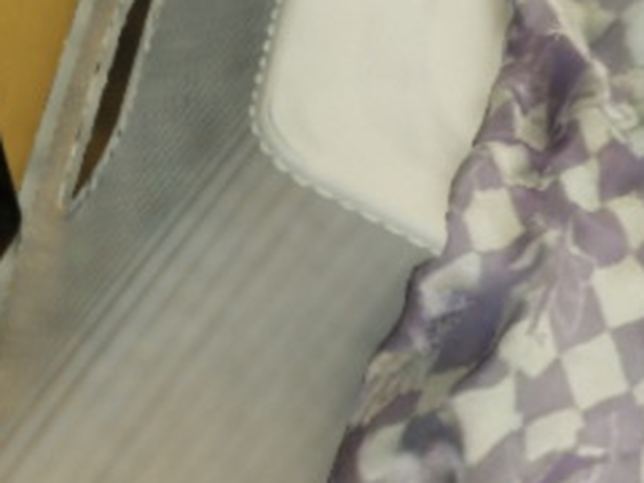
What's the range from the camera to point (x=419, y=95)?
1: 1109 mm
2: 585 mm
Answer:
1
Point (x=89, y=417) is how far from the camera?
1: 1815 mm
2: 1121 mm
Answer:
2
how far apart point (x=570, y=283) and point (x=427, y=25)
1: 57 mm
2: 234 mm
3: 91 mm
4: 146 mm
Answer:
3
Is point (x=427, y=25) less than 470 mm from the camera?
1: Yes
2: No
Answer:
2
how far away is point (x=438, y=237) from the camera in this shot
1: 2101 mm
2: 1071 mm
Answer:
2
